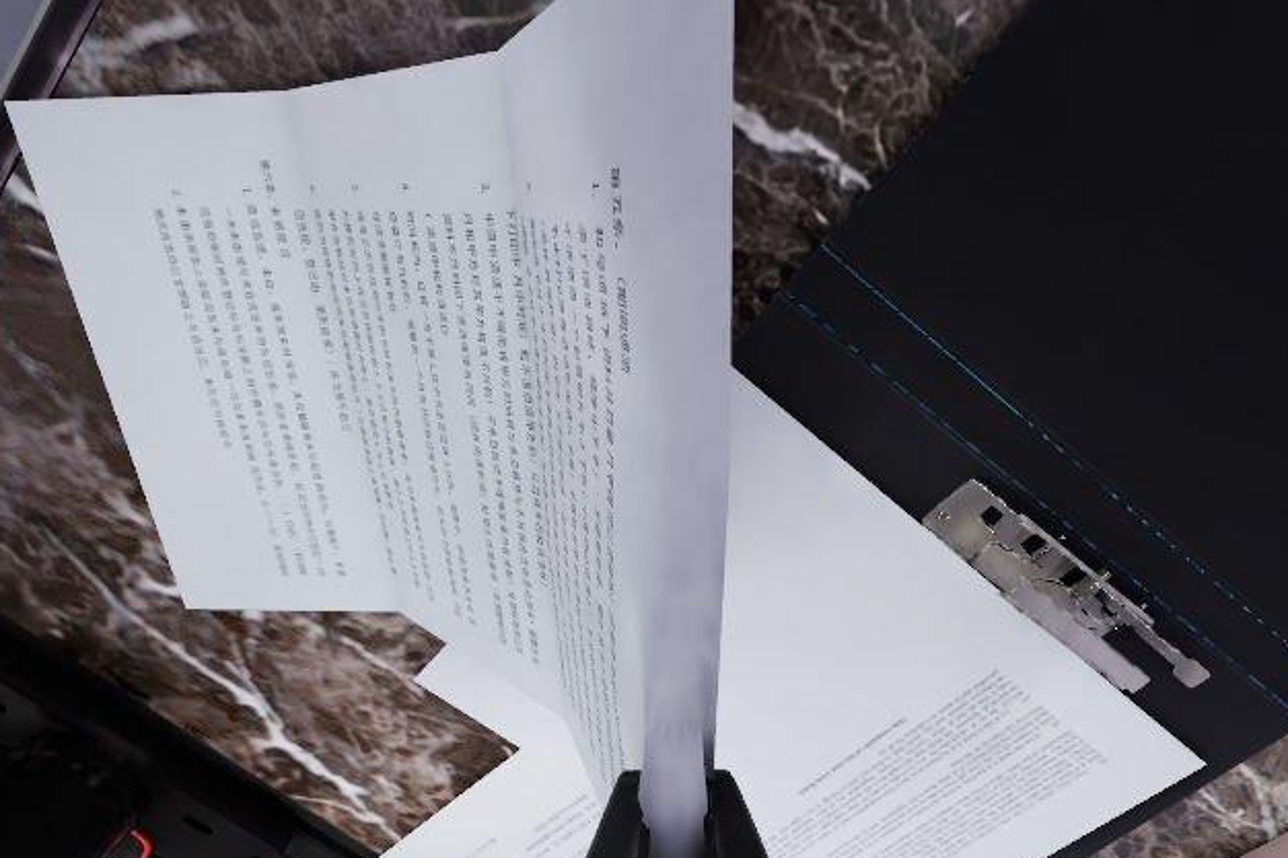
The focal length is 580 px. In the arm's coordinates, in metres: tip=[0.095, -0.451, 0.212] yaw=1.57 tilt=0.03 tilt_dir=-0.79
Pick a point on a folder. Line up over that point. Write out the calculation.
Folder: at (1052, 394)
Where the gripper would land: (679, 424)
Offset right in the image: about 0.134 m
Offset up in the image: about 0.014 m
Image right, in the arm's axes = (cos(yaw), sin(yaw)) = (cos(1.57), sin(1.57)) = (0.001, 1.000)
Image up, in the arm's axes = (-sin(yaw), cos(yaw)) = (-1.000, 0.001)
Move = offset right * image right + offset up * image up = 0.134 * (0.001, 1.000) + 0.014 * (-1.000, 0.001) = (-0.014, 0.134) m
New position = tip + move = (0.095, -0.451) + (-0.014, 0.134) = (0.081, -0.317) m
Length of the move = sqrt((-0.014)^2 + 0.134^2) = 0.135 m
Lined up already (within 0.02 m)? 0.135 >= 0.02, so no
